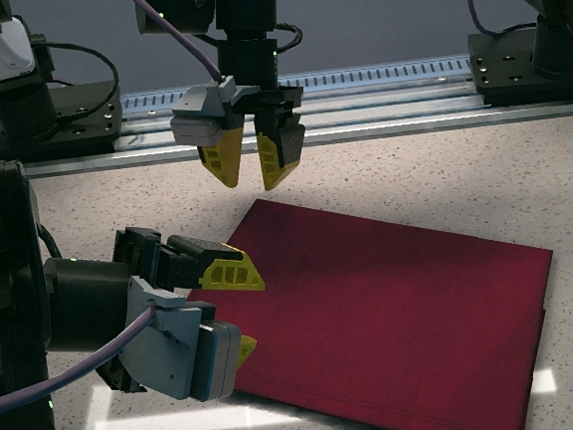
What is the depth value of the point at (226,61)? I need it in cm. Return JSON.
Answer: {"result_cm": 75.5}
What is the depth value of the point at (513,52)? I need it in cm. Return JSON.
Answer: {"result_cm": 95.8}
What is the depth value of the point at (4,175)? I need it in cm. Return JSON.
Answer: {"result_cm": 41.9}
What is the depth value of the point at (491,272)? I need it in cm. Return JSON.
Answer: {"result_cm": 72.6}
